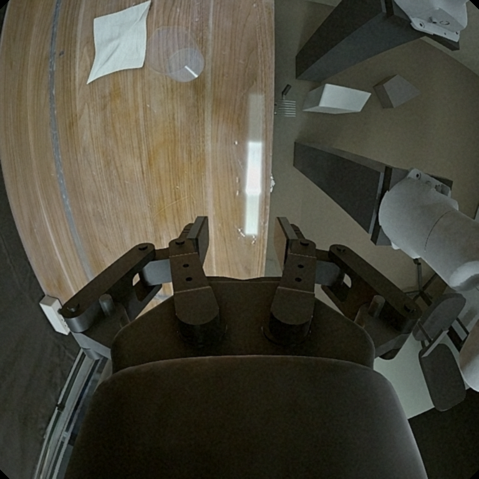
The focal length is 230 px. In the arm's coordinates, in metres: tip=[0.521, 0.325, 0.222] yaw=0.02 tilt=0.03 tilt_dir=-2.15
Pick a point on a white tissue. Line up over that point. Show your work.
White tissue: pixel (127, 31)
Where the gripper would land: (242, 165)
Gap right in the picture ≈ -0.214 m
Gap up in the picture ≈ 0.282 m
Picture right, in the arm's axes = (cos(yaw), sin(yaw)) = (cos(0.02), sin(0.02)) = (1.000, 0.020)
Picture up, in the arm's axes = (-sin(yaw), cos(yaw)) = (-0.020, 1.000)
Move = gap right × picture right + gap up × picture up = -0.214 × (1.000, 0.020) + 0.282 × (-0.020, 1.000) = (-0.220, 0.278) m
New position = tip + move = (0.521, 0.325) + (-0.220, 0.278) = (0.301, 0.603) m
Distance to move = √((-0.220)² + 0.278²) = 0.355 m
Lined up to begin with (within 0.02 m)? 0.355 ≥ 0.02, so no
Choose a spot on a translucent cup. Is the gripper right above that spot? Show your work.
Translucent cup: pixel (169, 44)
Where the gripper would land: (242, 165)
Gap right in the picture ≈ -0.120 m
Gap up in the picture ≈ 0.221 m
Picture right, in the arm's axes = (cos(yaw), sin(yaw)) = (cos(0.02), sin(0.02)) = (1.000, 0.020)
Picture up, in the arm's axes = (-sin(yaw), cos(yaw)) = (-0.020, 1.000)
Move = gap right × picture right + gap up × picture up = -0.120 × (1.000, 0.020) + 0.221 × (-0.020, 1.000) = (-0.124, 0.219) m
New position = tip + move = (0.521, 0.325) + (-0.124, 0.219) = (0.397, 0.544) m
Distance to move = √((-0.124)² + 0.219²) = 0.252 m
Lined up (within 0.02 m)? 0.252 ≥ 0.02, so no
